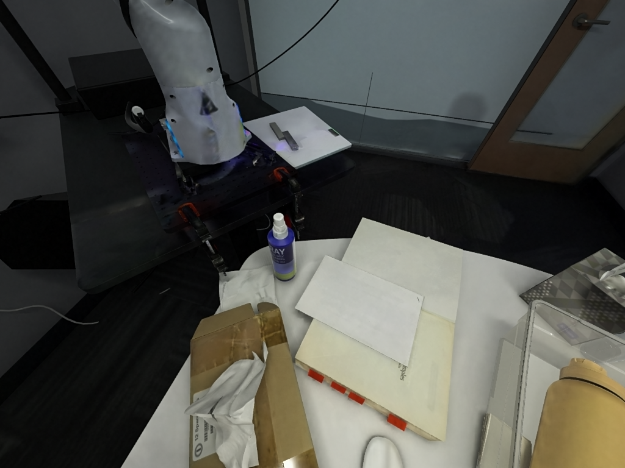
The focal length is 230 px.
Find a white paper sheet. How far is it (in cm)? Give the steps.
Pixel: (360, 316)
Edge pixels: (312, 277), (415, 331)
Size in pixels = sqrt((415 - 312)^2 + (331 - 277)^2) = 116 px
Actual size: about 21.5 cm
Distance from the camera = focal length * actual size / size in pixels = 230 * 21.5 / 116 = 42.6 cm
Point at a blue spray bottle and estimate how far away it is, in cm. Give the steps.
Pixel: (280, 262)
Edge pixels: (271, 256), (295, 253)
Size in pixels = sqrt((295 - 271)^2 + (256 - 253)^2) = 24 px
Actual size: about 4.9 cm
Distance from the camera = focal length * actual size / size in pixels = 230 * 4.9 / 24 = 47.0 cm
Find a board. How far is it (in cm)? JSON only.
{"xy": [301, 125], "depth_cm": 69.6}
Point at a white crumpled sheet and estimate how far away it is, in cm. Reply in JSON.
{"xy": [236, 453], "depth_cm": 27.5}
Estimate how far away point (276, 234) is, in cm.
40.8
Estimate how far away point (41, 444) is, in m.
0.855
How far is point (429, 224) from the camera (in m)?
1.643
